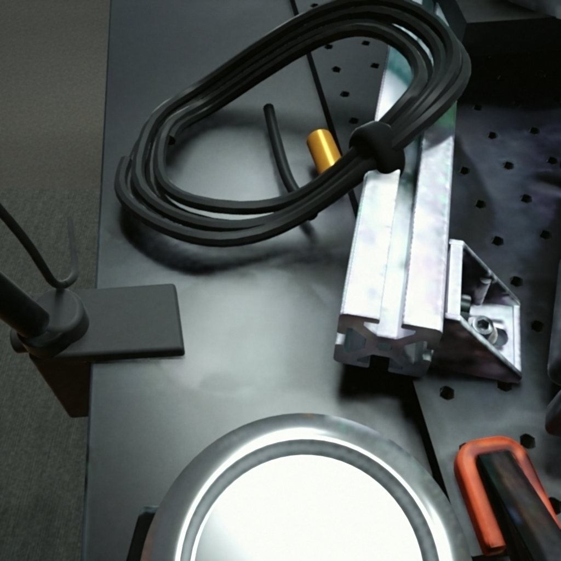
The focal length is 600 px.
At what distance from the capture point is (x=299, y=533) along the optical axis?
9.5 cm

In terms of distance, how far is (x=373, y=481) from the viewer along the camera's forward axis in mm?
101

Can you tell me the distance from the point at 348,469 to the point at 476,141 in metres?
0.288

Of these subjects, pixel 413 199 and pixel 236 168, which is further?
pixel 236 168

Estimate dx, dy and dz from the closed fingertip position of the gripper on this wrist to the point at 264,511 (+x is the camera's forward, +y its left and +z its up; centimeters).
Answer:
(-3.9, 0.6, 1.8)

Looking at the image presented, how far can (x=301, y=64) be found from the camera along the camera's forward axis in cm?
41.3

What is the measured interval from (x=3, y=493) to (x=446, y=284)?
3.760 feet

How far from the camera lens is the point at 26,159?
1669 mm

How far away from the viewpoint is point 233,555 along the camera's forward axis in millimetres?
93

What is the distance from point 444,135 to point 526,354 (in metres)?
0.109

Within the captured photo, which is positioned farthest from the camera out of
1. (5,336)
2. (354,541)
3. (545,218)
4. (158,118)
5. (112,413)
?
(5,336)

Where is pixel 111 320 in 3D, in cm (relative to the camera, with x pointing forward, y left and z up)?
(28.5, 8.0, -1.9)

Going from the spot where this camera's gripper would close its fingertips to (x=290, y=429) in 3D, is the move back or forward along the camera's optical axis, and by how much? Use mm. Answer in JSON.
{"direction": "back", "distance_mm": 33}

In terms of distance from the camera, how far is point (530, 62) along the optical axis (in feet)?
1.283

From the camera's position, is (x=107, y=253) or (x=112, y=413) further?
(x=107, y=253)

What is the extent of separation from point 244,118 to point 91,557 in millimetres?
261

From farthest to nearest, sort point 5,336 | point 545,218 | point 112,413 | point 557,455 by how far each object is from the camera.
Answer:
point 5,336
point 545,218
point 112,413
point 557,455

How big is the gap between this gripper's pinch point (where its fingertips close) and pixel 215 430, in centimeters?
12.8

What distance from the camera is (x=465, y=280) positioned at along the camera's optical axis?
26.8 cm

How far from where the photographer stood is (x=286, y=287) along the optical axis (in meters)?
0.304

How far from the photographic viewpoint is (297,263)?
12.33 inches

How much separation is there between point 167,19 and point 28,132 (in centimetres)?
145.5

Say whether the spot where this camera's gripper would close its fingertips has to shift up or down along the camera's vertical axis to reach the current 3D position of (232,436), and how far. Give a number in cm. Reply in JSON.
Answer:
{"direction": "up", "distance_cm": 2.8}

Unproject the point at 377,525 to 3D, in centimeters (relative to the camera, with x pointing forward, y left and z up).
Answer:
(9.6, -1.5, -3.9)

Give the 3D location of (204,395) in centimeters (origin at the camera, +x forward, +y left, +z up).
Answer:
(27.0, 3.4, -5.2)

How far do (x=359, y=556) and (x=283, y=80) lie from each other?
1.170 ft

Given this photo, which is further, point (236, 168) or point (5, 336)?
point (5, 336)
